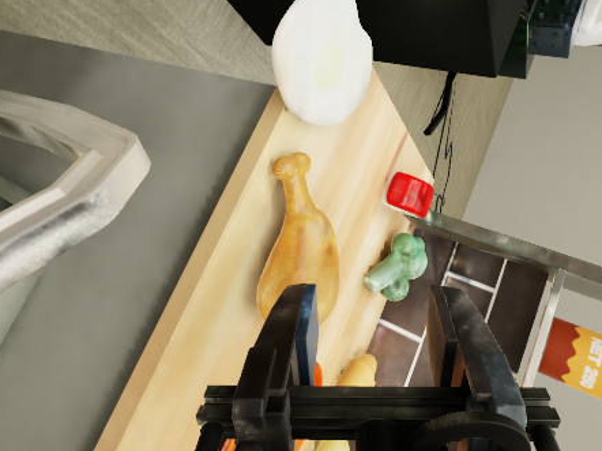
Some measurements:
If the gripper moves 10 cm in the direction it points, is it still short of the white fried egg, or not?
no
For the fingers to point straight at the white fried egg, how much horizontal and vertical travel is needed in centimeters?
2.7 left / 8.0 up
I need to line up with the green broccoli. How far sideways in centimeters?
2.3 right
